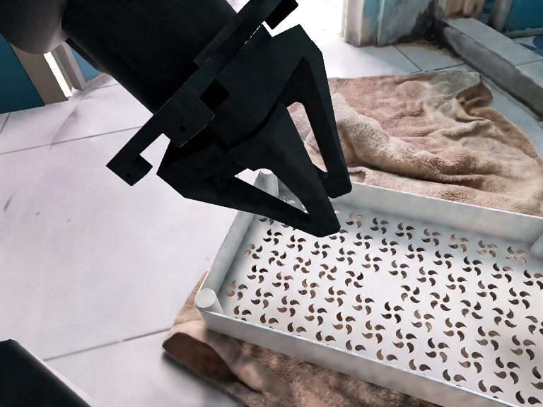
Quick one: depth of the white perforated shelf at pixel 443,211?
(1) 396 mm
(2) 609 mm
1

In this photo, does the spot at pixel 494,68 lie less than 300 mm from the point the shot was taken from?
(1) No
(2) Yes
1

Please give distance of the spot at pixel 310,398 from the white perforated shelf at pixel 443,211.
(1) 231 mm
(2) 117 mm
1

How far back from the lens is the spot at pixel 262,26?
(1) 150 mm
(2) 251 mm
(3) 89 mm
(4) 421 mm
1

What's the camera-distance offset of the spot at pixel 368,249 beyond the spot at pixel 245,9?
(1) 548 mm
(2) 283 mm
2

Please tell me the depth of the spot at pixel 104,237 as seen from the camera.
(1) 802 mm
(2) 486 mm
2

How far away from the viewer does the spot at pixel 342,131 sit?
(1) 273 mm
(2) 498 mm
(3) 907 mm
(4) 150 mm
2

camera to the spot at pixel 310,398 distance pls
(1) 318 mm
(2) 107 mm
(3) 185 mm
1

